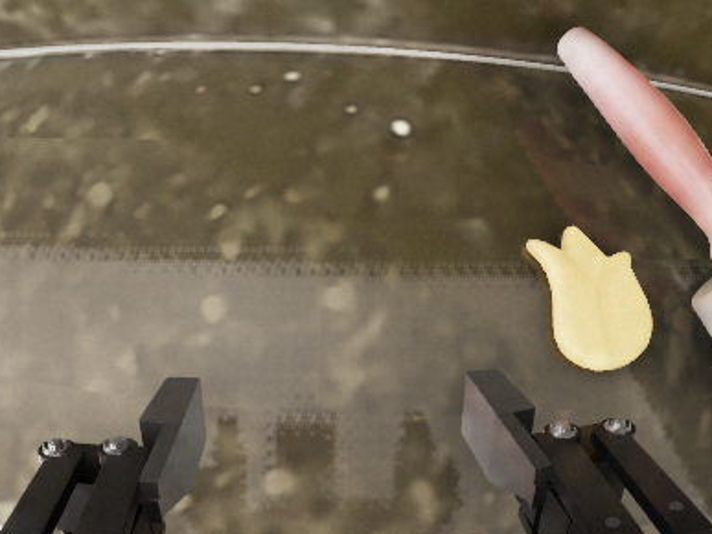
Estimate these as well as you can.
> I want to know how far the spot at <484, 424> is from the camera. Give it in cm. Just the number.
9.7
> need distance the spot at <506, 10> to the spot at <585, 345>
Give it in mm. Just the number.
119
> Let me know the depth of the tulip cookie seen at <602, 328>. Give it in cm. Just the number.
14.8
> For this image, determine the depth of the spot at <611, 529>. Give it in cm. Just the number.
5.7
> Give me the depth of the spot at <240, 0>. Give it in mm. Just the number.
167
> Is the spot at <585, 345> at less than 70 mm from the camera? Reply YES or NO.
NO.
